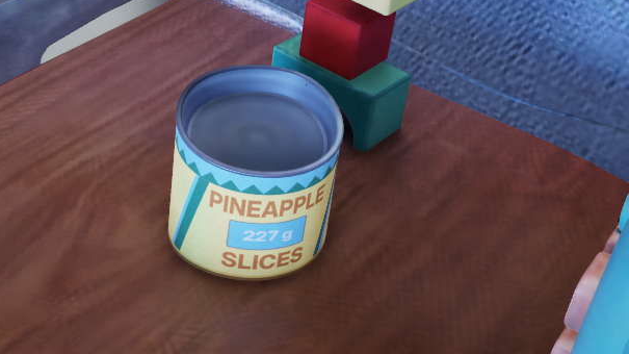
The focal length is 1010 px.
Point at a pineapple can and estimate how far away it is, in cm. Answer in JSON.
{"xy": [269, 185], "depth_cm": 36.2}
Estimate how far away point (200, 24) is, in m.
0.550
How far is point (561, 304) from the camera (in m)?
0.393
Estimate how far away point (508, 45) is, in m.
0.641
